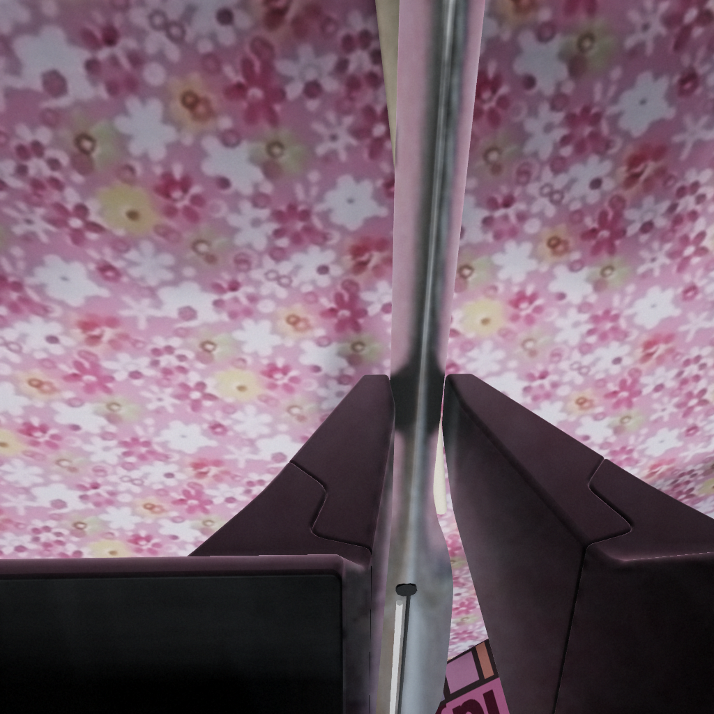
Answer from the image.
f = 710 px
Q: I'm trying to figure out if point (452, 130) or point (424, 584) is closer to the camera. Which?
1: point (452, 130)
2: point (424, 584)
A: 1
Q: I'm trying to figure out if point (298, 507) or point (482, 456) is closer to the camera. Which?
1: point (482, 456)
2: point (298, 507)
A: 2
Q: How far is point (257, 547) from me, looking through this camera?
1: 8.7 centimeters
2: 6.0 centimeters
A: 2
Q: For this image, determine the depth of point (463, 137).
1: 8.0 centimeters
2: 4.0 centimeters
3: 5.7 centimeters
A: 1
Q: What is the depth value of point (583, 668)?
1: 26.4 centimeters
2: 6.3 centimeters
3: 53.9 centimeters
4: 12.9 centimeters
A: 2
